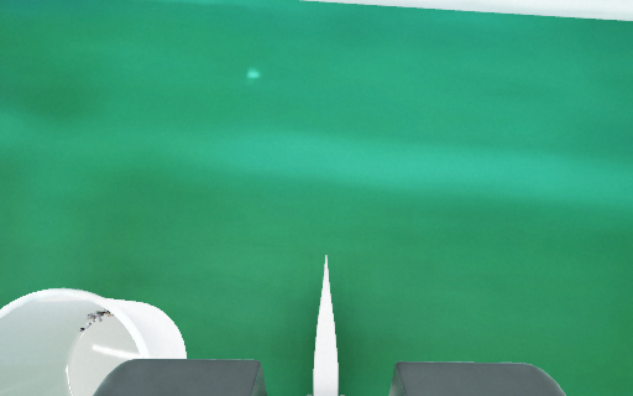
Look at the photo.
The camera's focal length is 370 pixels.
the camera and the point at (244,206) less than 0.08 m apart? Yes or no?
no
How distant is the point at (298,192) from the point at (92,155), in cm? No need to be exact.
11 cm
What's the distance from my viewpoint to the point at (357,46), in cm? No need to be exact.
20 cm
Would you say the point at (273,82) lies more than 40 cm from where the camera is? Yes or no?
no
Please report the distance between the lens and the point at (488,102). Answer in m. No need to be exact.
0.19 m
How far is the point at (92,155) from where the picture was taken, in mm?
196 mm
